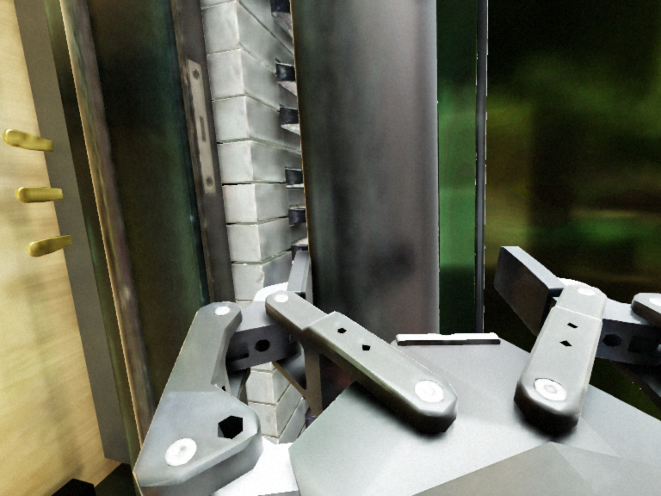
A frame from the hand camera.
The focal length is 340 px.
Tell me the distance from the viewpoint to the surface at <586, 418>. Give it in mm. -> 71 millimeters
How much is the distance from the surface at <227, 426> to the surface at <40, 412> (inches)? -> 38.8 inches
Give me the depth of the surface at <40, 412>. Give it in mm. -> 758 millimeters
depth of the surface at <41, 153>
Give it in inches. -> 30.1 inches
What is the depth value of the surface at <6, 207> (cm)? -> 70.1 centimeters
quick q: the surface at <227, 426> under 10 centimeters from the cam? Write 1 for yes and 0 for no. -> 1
